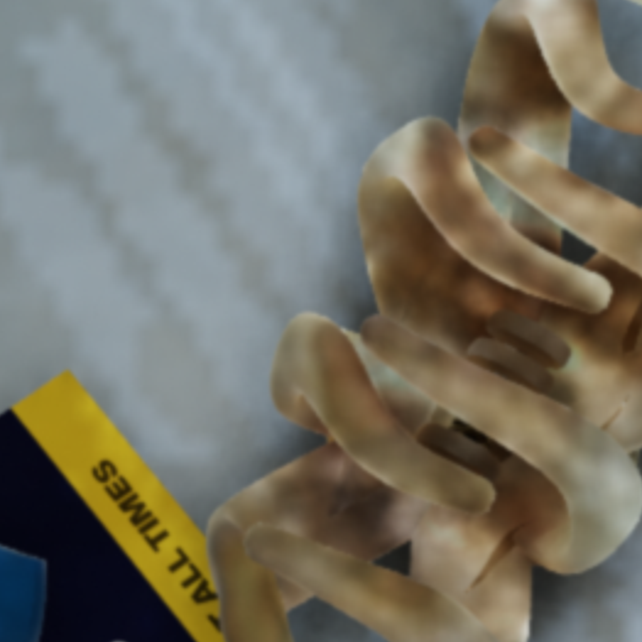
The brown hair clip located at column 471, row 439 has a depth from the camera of 13.5 in.
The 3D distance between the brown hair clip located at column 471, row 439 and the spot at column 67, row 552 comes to 1.6 in.
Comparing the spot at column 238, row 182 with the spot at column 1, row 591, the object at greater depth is the spot at column 238, row 182.
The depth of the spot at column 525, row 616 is 12.9 in.
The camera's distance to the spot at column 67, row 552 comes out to 13.5 in.
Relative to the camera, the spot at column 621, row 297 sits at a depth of 13.6 in.
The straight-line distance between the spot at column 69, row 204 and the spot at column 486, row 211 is 2.2 in.
